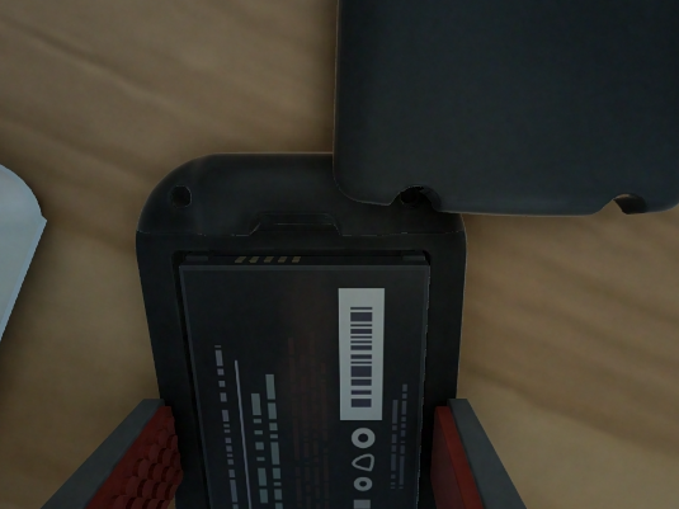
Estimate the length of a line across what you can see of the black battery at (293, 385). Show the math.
Actual size ≈ 5.2 cm
Endpoints: (194, 385), (423, 385)
Apparent size = 423 − 194 = 229 px
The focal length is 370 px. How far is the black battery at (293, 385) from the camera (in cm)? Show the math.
Distance from the camera = focal length × actual size ÷ apparent size = 370 × 5.2 ÷ 229 = 8.4 cm
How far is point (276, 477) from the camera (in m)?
0.091
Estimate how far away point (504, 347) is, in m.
0.103
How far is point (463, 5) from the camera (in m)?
0.062
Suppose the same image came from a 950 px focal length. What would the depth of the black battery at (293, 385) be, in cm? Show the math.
Distance from the camera = focal length × actual size ÷ apparent size = 950 × 5.2 ÷ 229 = 21.6 cm
